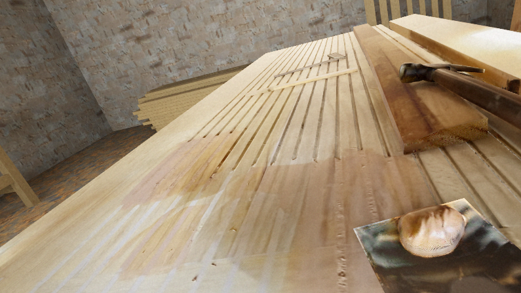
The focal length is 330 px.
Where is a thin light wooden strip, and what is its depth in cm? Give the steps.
Pixel: (271, 89)
Endpoints: (245, 95), (357, 69)
Size in pixels = √((357 - 245)² + (95 - 69)²) = 115 px
Physical size ≈ 31.3 cm
Depth = focal length · physical size / size in pixels = 330 · 31.3 / 115 = 89.8 cm
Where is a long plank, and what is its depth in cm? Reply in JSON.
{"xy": [434, 105], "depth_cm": 43.2}
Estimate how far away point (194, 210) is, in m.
0.386
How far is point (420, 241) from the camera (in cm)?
23.6
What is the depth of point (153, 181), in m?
0.504
